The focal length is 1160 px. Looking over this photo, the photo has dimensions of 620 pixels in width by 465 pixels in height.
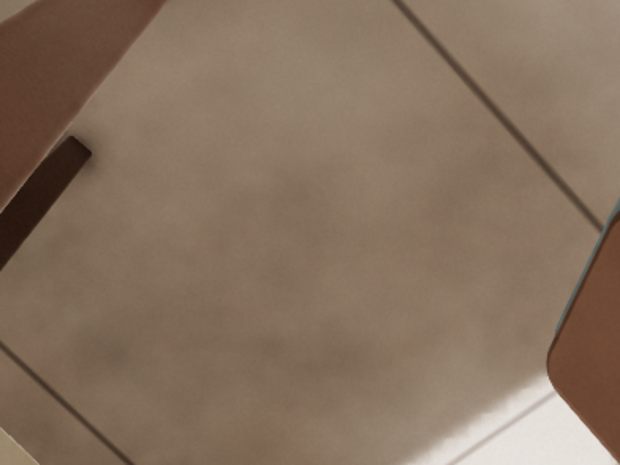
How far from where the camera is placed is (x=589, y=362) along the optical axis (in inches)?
3.56

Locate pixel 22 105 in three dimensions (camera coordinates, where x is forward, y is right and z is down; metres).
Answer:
(0.515, -0.129, -0.057)

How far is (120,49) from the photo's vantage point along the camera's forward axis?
0.663m

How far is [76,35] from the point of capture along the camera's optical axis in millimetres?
620

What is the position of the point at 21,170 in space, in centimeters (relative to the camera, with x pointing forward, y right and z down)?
(47.7, -12.0, -2.6)

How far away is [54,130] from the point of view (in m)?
0.526

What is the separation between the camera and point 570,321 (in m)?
0.092

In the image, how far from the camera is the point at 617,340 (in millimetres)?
88

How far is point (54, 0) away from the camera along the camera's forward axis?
24.65 inches

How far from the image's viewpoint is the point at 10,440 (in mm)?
226

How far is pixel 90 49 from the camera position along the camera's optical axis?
24.58 inches
